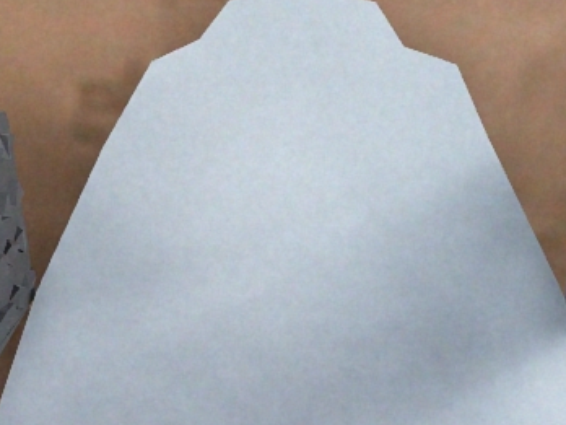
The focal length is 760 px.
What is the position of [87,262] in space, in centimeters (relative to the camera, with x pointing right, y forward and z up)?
(-2.4, 9.3, -0.6)

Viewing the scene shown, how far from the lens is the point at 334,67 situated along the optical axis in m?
0.090

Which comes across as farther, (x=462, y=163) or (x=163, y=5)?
(x=163, y=5)

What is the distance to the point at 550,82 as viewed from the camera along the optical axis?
12.2 centimetres

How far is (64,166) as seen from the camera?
0.125 m

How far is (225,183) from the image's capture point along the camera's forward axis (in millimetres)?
92

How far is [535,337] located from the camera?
97 millimetres

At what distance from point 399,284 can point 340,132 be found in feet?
0.067

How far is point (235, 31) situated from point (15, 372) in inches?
2.00

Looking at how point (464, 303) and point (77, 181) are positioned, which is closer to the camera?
point (464, 303)

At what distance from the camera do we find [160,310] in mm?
95

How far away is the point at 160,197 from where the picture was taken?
92 millimetres

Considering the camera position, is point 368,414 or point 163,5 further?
point 163,5

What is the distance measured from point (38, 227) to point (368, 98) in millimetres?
65

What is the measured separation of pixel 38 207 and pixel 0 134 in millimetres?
43

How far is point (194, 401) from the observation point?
0.320 feet

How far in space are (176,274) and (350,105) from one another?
3.0 cm

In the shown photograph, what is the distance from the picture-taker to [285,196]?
0.092 meters

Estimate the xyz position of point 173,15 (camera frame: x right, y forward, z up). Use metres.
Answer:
(-0.017, 0.120, 0.031)

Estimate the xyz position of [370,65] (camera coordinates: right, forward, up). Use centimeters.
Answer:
(1.0, 9.0, 1.7)

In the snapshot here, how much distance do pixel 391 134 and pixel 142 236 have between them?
3.3 centimetres
